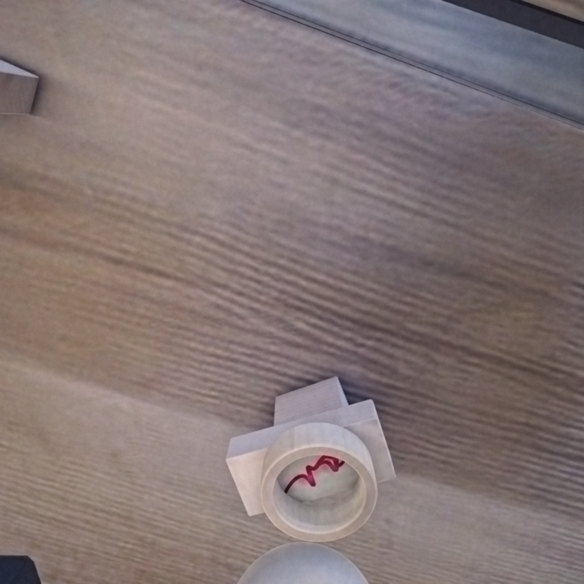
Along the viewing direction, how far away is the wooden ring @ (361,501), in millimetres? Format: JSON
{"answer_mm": 195}

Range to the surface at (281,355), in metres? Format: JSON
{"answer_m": 0.24}

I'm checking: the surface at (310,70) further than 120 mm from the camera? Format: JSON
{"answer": true}

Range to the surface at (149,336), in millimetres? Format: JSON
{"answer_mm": 241}

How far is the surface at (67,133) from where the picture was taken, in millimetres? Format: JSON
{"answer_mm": 215}

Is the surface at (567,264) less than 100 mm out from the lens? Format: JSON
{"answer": false}

